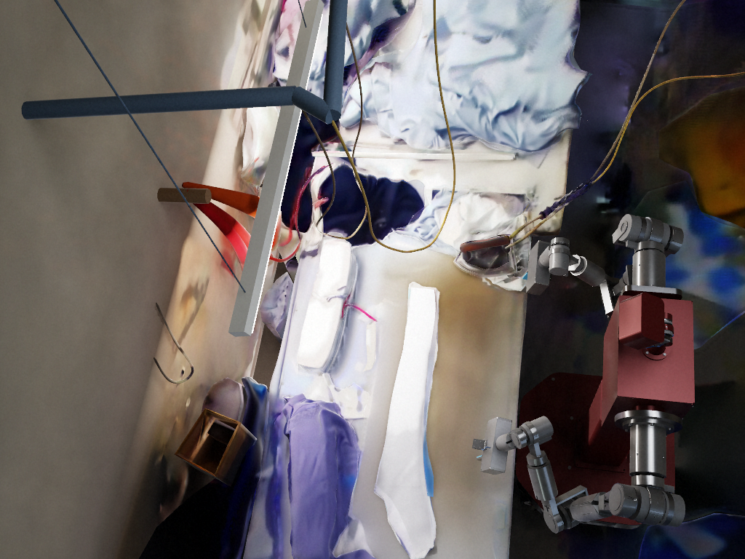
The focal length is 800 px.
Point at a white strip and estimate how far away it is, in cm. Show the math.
Pixel: (409, 402)
Endpoints: (399, 486), (413, 287)
Apparent size = √((413 − 399)² + (486 − 287)²) = 199 px
Real size ≈ 64.8 cm
Distance = focal length × real size ÷ apparent size = 800 × 64.8 ÷ 199 = 260.5 cm
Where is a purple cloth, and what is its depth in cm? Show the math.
Pixel: (328, 435)
Endpoints: (288, 479), (357, 474)
Apparent size = √((357 − 288)² + (479 − 474)²) = 69 px
Real size ≈ 21.7 cm
Distance = focal length × real size ÷ apparent size = 800 × 21.7 ÷ 69 = 251.6 cm
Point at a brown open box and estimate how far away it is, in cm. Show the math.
Pixel: (204, 446)
Endpoints: (201, 472), (231, 418)
Apparent size = √((231 − 201)² + (472 − 418)²) = 62 px
Real size ≈ 17.9 cm
Distance = focal length × real size ÷ apparent size = 800 × 17.9 ÷ 62 = 231.0 cm
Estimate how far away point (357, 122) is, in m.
3.001
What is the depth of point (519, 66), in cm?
294.0
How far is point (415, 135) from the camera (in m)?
2.908
